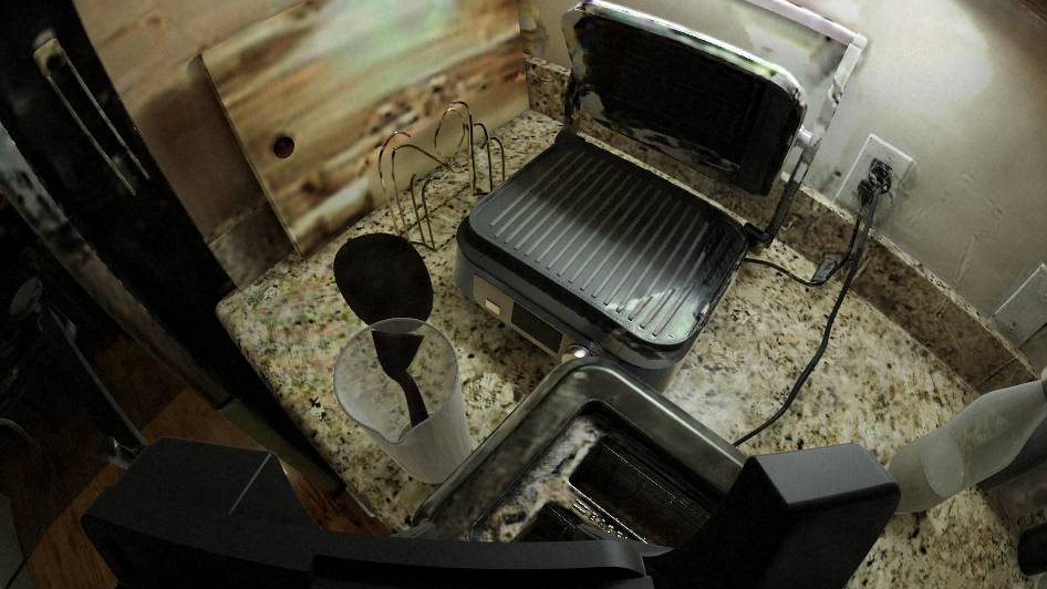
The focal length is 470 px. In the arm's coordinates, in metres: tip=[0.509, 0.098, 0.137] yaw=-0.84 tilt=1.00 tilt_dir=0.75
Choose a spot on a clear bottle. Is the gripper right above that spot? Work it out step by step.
Clear bottle: pixel (962, 445)
Going straight down, the gripper lands at: (510, 558)
Error right in the image ≈ 0.419 m
Error up in the image ≈ 0.035 m
Image right, in the arm's axes = (cos(yaw), sin(yaw)) = (cos(-0.84), sin(-0.84)) = (0.667, -0.745)
Image up, in the arm's axes = (-sin(yaw), cos(yaw)) = (0.745, 0.667)
Move = error right * image right + error up * image up = 0.419 * (0.667, -0.745) + 0.035 * (0.745, 0.667) = (0.306, -0.289) m
Goal = tip + move = (0.509, 0.098) + (0.306, -0.289) = (0.815, -0.191) m
Distance to move = sqrt(0.306^2 + (-0.289)^2) = 0.421 m
Lined up (within 0.02 m)? 0.421 >= 0.02, so no
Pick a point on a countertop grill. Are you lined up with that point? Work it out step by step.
Countertop grill: pixel (645, 244)
Going straight down, the gripper lands at: (510, 558)
Error right in the image ≈ 0.149 m
Error up in the image ≈ 0.324 m
Image right, in the arm's axes = (cos(yaw), sin(yaw)) = (cos(-0.84), sin(-0.84)) = (0.667, -0.745)
Image up, in the arm's axes = (-sin(yaw), cos(yaw)) = (0.745, 0.667)
Move = error right * image right + error up * image up = 0.149 * (0.667, -0.745) + 0.324 * (0.745, 0.667) = (0.341, 0.105) m
Goal = tip + move = (0.509, 0.098) + (0.341, 0.105) = (0.850, 0.203) m
Distance to move = sqrt(0.341^2 + 0.105^2) = 0.357 m
Lined up (within 0.02 m)? 0.357 >= 0.02, so no
